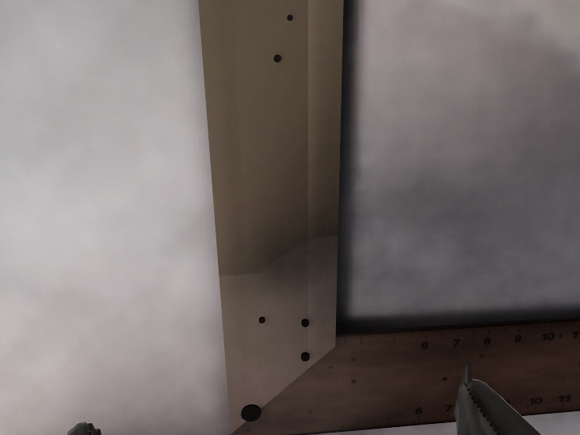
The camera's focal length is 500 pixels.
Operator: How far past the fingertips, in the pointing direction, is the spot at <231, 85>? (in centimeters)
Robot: Roughly 5.3 centimeters ahead of the tips.
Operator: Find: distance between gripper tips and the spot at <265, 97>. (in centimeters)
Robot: Around 7.1 centimeters, I'd say.
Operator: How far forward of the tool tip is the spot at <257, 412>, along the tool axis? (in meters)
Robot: Around 0.037 meters to go.
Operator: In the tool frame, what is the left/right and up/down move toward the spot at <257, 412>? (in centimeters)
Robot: Move the gripper 0.9 centimeters left and 4.8 centimeters down.
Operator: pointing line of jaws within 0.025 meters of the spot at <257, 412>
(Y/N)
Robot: N
